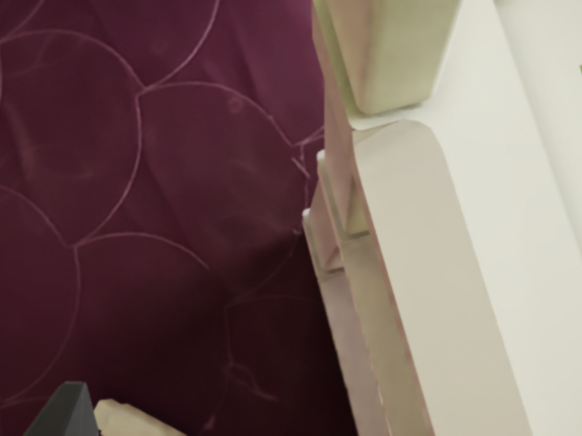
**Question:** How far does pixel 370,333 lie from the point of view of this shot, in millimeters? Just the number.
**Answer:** 413

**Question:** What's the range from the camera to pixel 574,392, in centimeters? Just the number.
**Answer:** 21.8

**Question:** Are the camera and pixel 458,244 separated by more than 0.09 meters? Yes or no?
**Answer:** Yes.

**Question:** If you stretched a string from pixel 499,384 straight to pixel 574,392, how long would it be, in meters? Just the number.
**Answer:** 0.017

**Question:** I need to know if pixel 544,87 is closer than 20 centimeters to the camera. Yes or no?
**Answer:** No.

